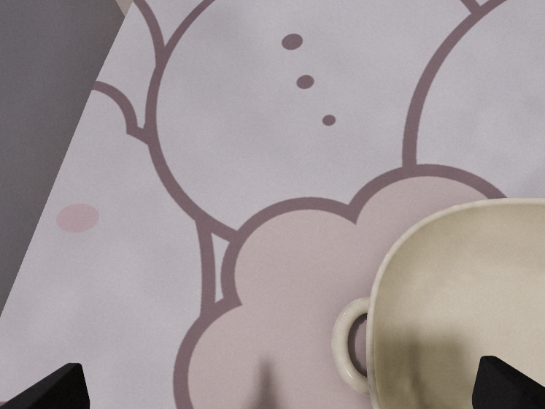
More than 70 centimeters between the camera and the spot at pixel (240, 187)? Return JSON.
Answer: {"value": false}
Distance of the spot at pixel (352, 375) from the lens, in centimeters? Roughly is fine. Return JSON.
Answer: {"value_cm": 24}
Say the depth of the spot at pixel (384, 283). (in centimeters) Roughly is fine. Return JSON.
Answer: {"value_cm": 27}
Determine whether the spot at pixel (522, 163) is positioned at a distance of less than 60 centimeters from the camera. Return JSON.
Answer: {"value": true}
